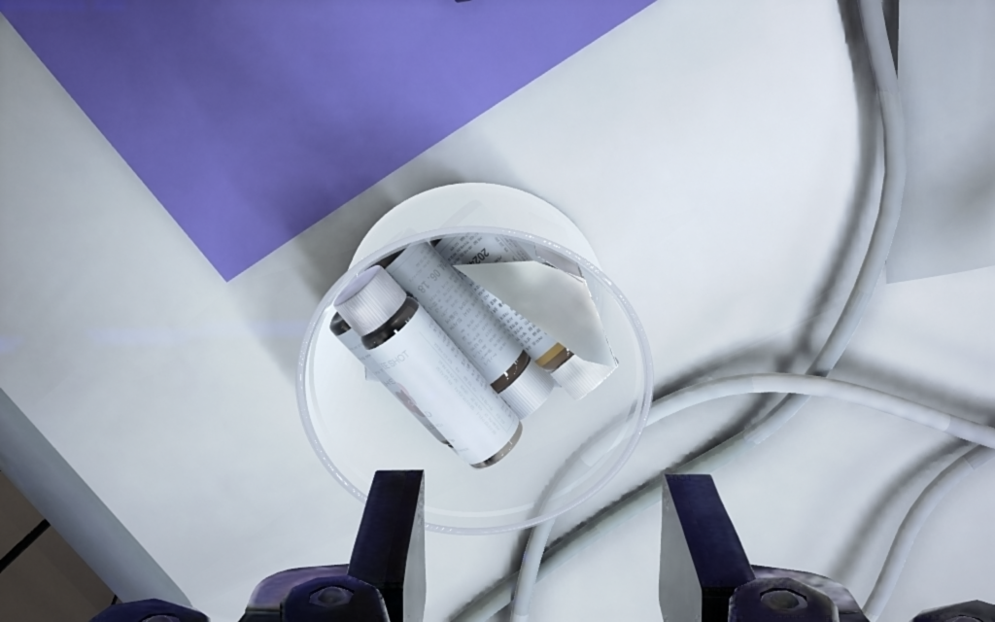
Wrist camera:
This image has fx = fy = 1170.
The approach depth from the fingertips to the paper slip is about 22.1 cm.
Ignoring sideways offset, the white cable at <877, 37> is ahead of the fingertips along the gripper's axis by 24.5 cm.
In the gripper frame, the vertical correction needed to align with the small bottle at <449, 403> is 5.4 cm down.
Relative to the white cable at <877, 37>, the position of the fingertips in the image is lower.
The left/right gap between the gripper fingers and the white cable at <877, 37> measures 12.3 cm right.
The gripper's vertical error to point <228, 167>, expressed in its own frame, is 1.8 cm up.
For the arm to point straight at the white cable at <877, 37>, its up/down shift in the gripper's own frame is 6.5 cm up.
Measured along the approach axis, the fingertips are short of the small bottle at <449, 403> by 21.0 cm.
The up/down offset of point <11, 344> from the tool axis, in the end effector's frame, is 5.2 cm down.
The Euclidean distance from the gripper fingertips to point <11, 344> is 34.2 cm.
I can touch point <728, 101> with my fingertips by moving 7.7 cm right, 4.2 cm up and 26.5 cm forward.
